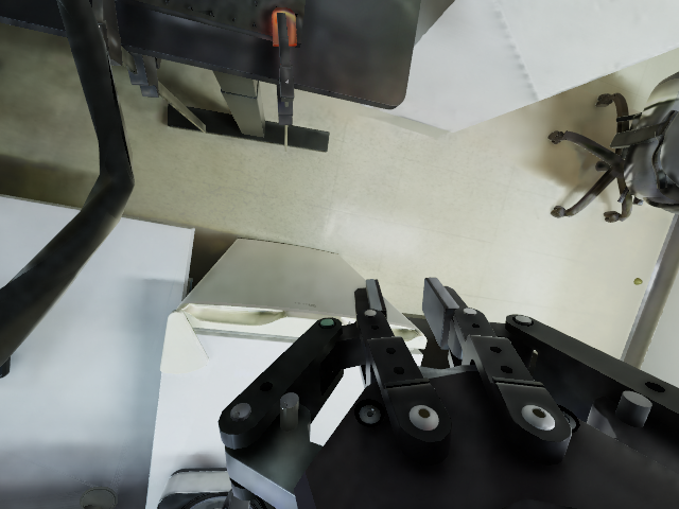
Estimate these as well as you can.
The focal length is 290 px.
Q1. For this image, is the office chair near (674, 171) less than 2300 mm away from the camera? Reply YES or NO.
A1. YES

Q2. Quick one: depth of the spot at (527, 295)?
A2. About 1674 mm

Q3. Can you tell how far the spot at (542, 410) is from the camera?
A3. About 65 mm

